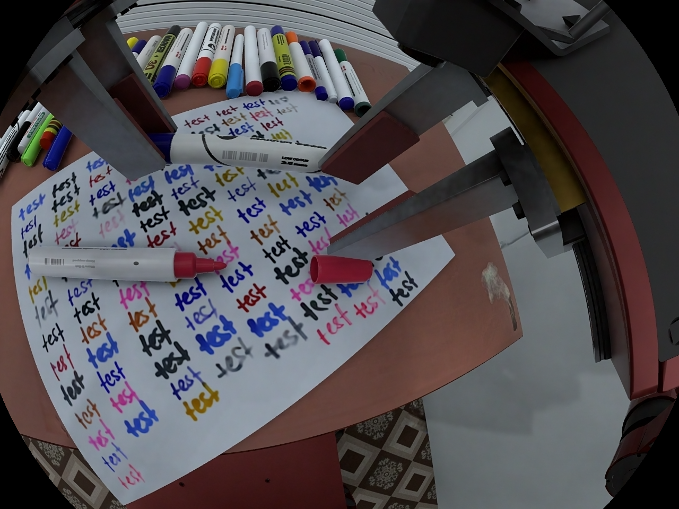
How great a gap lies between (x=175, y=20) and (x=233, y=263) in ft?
1.84

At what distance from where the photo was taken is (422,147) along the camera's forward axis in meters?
0.25

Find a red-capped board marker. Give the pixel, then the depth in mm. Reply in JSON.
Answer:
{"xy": [203, 67], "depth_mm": 154}

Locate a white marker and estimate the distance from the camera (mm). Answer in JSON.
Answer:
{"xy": [257, 86], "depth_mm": 170}

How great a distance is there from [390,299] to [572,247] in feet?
0.39

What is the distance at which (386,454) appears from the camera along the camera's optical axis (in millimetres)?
803

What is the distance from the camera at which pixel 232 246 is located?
132 millimetres

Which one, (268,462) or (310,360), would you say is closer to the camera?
(310,360)

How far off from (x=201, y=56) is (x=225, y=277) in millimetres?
208

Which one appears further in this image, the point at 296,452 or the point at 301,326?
the point at 296,452

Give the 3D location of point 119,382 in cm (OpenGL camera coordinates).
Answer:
(-11.1, -6.4, -8.1)

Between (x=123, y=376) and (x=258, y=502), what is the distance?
1.826 feet

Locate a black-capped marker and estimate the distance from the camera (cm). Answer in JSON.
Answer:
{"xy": [265, 54], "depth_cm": 18.7}

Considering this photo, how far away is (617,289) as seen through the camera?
2.4cm

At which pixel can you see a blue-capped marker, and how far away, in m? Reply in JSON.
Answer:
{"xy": [160, 80], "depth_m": 0.132}

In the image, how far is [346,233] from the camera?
9.3cm

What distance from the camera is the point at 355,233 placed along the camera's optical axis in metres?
0.09

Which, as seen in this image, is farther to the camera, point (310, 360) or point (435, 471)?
point (435, 471)

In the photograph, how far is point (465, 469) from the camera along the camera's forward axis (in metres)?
0.67

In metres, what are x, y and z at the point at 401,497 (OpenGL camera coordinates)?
(0.279, -1.090, -0.733)

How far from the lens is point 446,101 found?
7.9 centimetres
